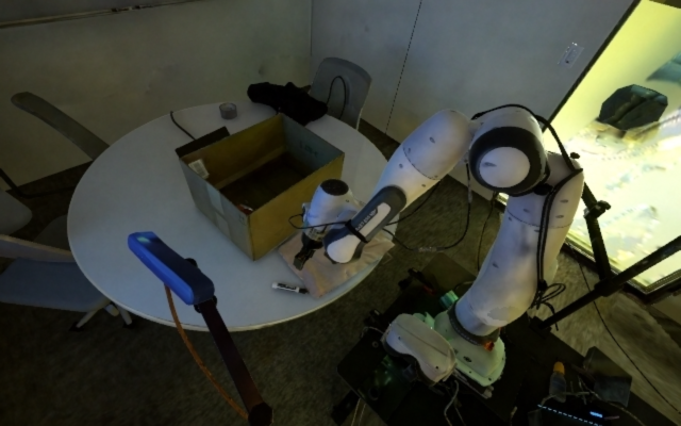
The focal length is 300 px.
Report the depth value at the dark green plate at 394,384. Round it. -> Its depth is about 0.8 m.
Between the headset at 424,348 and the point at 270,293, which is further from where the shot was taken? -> The point at 270,293, I'd say.
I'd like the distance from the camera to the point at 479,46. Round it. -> About 2.0 m from the camera.
